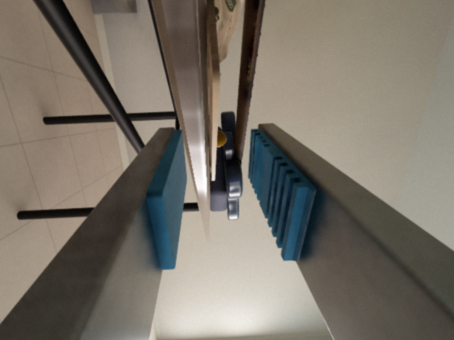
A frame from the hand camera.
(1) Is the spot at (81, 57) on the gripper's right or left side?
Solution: Left
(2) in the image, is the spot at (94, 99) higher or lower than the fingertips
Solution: Higher
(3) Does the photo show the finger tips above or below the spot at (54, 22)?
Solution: Below
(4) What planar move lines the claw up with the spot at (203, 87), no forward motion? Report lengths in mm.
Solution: Left: 5 millimetres, then up: 22 millimetres
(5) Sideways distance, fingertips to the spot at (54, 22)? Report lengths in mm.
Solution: Left: 135 millimetres
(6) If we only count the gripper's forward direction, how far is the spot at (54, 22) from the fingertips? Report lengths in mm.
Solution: 156 millimetres
